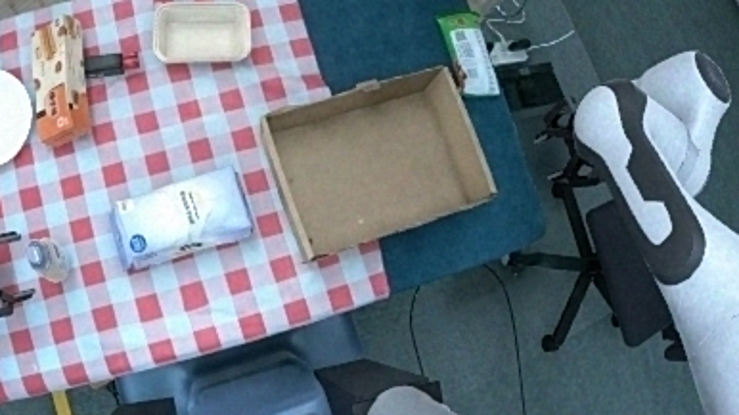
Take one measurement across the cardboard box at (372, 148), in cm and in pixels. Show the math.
Actual span ≈ 27.3 cm
Opposite edges: (353, 90), (400, 231)
Span in pixels = sqrt((400 - 353)^2 + (231 - 90)^2) = 149 px
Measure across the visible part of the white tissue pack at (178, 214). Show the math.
Actual span ≈ 11.6 cm
Opposite edges: (169, 183), (189, 252)
Span in pixels = sqrt((189 - 169)^2 + (252 - 183)^2) = 72 px
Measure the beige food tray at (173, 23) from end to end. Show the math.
Actual span ≈ 18.3 cm
Opposite edges: (153, 32), (250, 32)
Span in pixels = 250 - 153 = 97 px
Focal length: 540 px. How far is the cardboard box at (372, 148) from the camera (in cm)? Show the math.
Distance = focal length * actual span / span in pixels = 540 * 27.3 / 149 = 98.9 cm
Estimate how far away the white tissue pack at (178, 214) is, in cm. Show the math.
Distance = focal length * actual span / span in pixels = 540 * 11.6 / 72 = 87.0 cm
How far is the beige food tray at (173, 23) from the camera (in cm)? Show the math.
Distance = focal length * actual span / span in pixels = 540 * 18.3 / 97 = 101.9 cm
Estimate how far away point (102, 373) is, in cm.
83.3
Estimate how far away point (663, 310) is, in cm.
137.5
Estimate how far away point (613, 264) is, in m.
1.374
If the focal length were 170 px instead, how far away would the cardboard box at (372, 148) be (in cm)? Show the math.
Distance = focal length * actual span / span in pixels = 170 * 27.3 / 149 = 31.1 cm
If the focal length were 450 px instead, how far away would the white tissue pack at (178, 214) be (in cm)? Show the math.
Distance = focal length * actual span / span in pixels = 450 * 11.6 / 72 = 72.5 cm
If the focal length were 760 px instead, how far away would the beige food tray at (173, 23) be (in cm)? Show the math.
Distance = focal length * actual span / span in pixels = 760 * 18.3 / 97 = 143.4 cm
